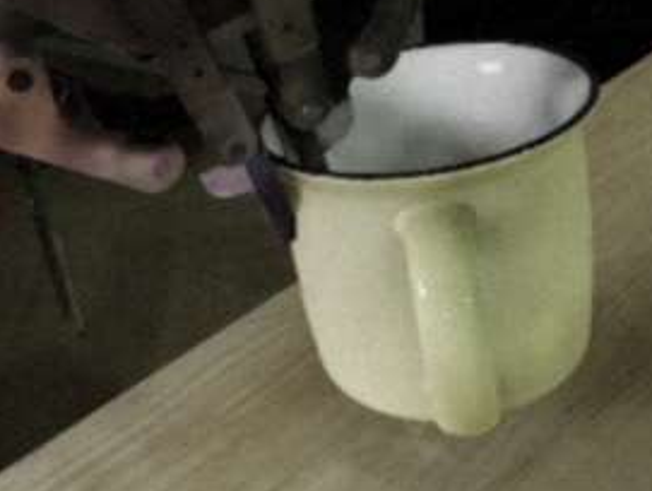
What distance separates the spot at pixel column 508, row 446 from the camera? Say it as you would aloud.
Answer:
thirty-two centimetres
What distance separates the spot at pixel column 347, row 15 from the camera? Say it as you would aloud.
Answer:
twenty-four centimetres
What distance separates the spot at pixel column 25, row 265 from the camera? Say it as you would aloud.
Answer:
one hundred ninety-four centimetres
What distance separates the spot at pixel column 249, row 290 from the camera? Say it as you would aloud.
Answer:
one hundred seventy-five centimetres
